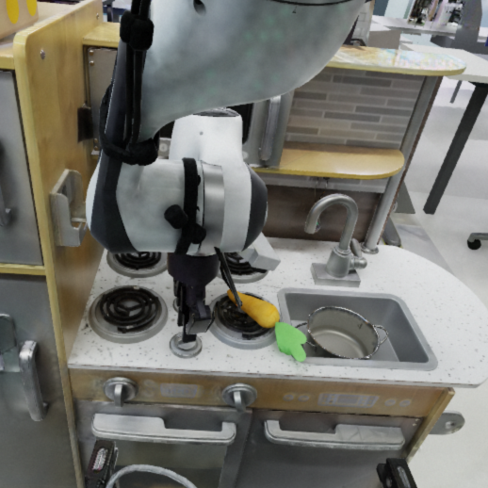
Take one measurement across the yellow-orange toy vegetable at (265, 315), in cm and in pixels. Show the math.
Real span ≈ 14.7 cm
Edge pixels: (243, 294), (306, 356)
Apparent span = √((306 - 243)² + (356 - 294)²) = 88 px
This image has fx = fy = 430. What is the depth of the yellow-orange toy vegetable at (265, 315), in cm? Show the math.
Distance = focal length × real span / apparent span = 430 × 14.7 / 88 = 71.8 cm
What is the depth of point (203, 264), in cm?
56.6
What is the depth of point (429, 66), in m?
0.667
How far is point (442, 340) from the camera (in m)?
0.773
